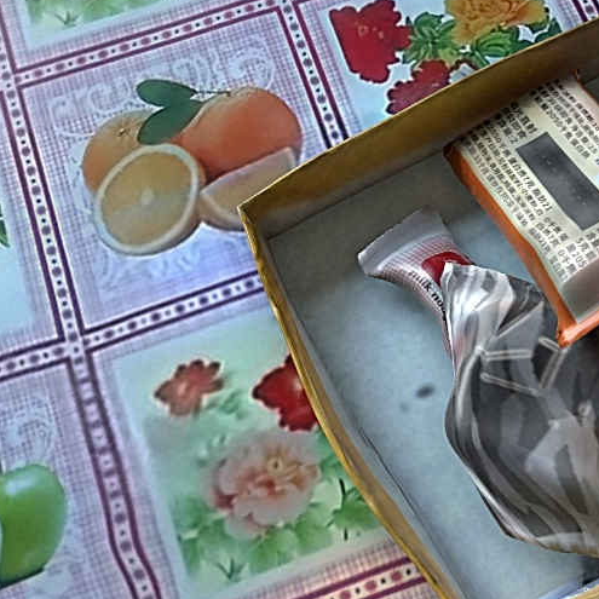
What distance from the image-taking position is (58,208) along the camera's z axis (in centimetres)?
49.0

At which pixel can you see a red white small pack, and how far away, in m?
[393,260], 0.443 m

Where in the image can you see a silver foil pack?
(514, 430)

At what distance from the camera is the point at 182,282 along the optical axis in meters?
0.473

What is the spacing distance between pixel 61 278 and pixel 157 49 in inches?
4.38

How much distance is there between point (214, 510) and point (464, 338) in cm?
11.2

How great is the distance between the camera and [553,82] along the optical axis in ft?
1.485

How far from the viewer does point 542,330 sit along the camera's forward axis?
1.318ft

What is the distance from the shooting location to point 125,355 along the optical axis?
18.23 inches

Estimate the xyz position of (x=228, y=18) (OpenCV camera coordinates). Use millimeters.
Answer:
(-31, -124, 514)

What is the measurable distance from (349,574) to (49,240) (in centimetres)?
18.2

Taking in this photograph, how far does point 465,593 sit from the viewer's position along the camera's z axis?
406 mm

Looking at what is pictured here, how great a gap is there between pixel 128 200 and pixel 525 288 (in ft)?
0.566

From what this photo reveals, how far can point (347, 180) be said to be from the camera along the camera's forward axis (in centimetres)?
46.1

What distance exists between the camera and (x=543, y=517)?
0.385 meters

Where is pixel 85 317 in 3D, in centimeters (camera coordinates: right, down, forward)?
(-8.4, 0.7, 47.1)
